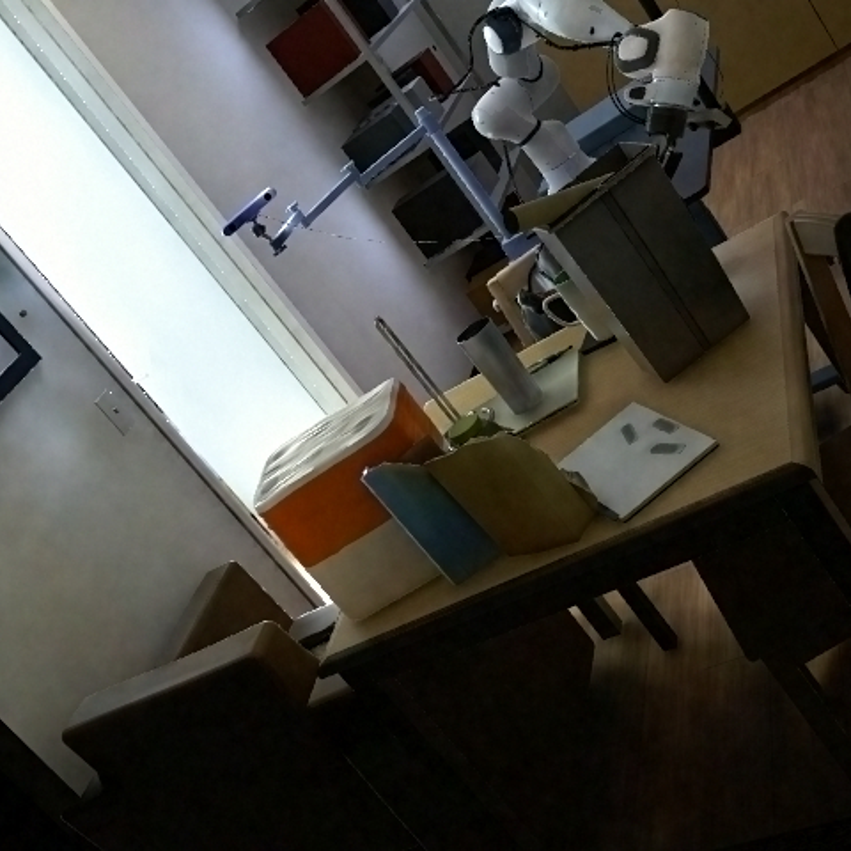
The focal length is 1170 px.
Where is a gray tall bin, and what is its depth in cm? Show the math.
Pixel: (685, 314)
Edges: (581, 172), (714, 345)
Size in pixels = sqrt((714 - 581)^2 + (345 - 172)^2) = 218 px
Actual size: about 38.1 cm
Distance = focal length * actual size / size in pixels = 1170 * 38.1 / 218 = 204.5 cm
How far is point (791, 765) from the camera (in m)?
2.241
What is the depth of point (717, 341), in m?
2.035
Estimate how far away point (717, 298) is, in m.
2.013
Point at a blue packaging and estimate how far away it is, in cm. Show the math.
Pixel: (463, 545)
Edges: (407, 532), (451, 494)
Size in pixels = sqrt((451 - 407)^2 + (532 - 494)^2) = 58 px
Actual size: about 9.6 cm
Distance = focal length * actual size / size in pixels = 1170 * 9.6 / 58 = 193.7 cm
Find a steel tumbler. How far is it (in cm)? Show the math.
Pixel: (483, 353)
Edges: (469, 325), (533, 407)
Size in pixels = sqrt((533 - 469)^2 + (407 - 325)^2) = 104 px
Actual size: about 20.3 cm
Distance = focal length * actual size / size in pixels = 1170 * 20.3 / 104 = 228.4 cm
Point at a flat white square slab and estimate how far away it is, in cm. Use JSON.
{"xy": [630, 467], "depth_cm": 187.2}
